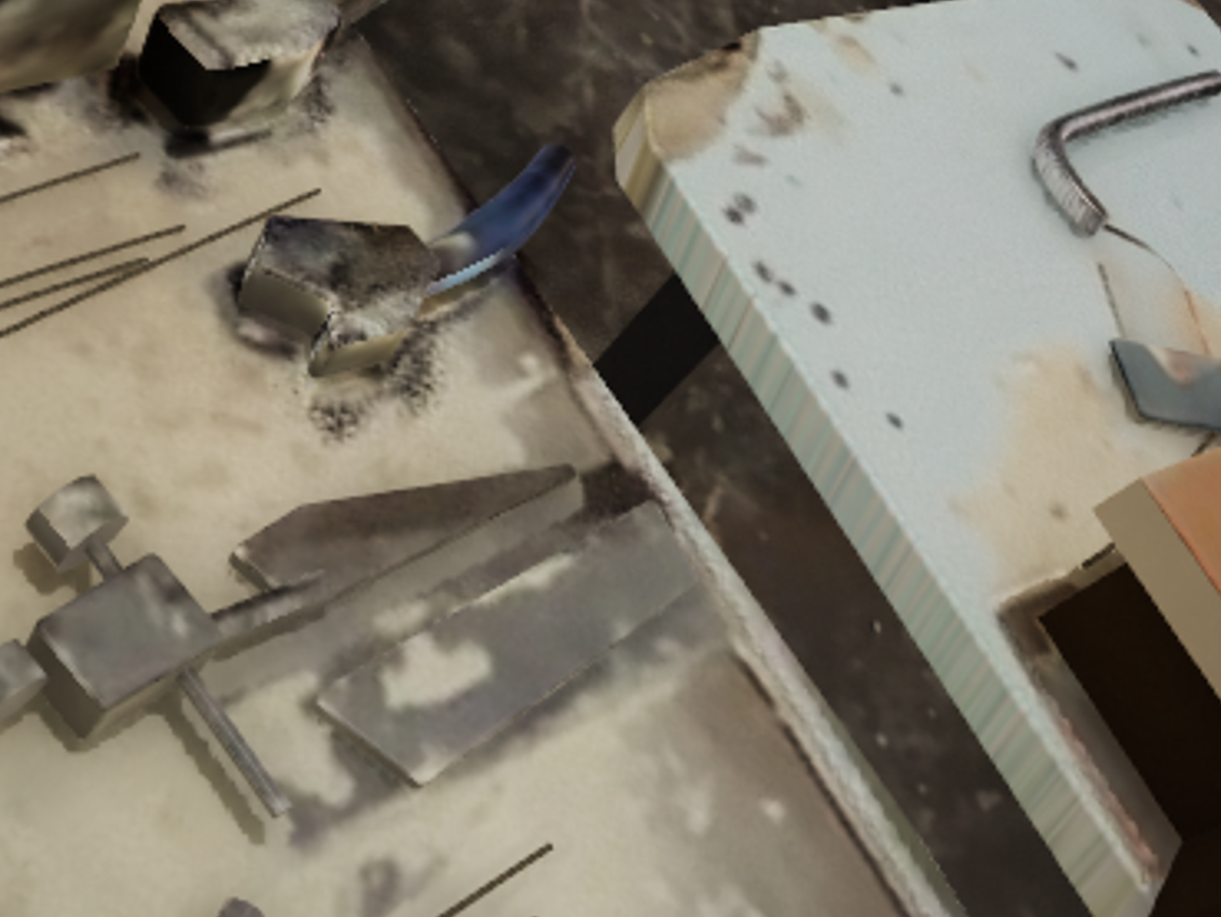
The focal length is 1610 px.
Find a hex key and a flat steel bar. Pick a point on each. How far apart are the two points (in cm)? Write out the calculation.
Hex key: at (1176, 91), depth ~ 46.9 cm
Flat steel bar: at (438, 693), depth ~ 31.7 cm
Gap across the image ~ 25.6 cm
Depth gap = 46.9 - 31.7 = 15.2 cm
Total distance = sqrt(gap across the image**2 + depth gap**2) = sqrt(25.6**2 + 15.2**2) = 29.8 cm
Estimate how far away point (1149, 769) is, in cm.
32.5
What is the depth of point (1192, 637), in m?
0.301
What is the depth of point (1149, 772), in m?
0.325
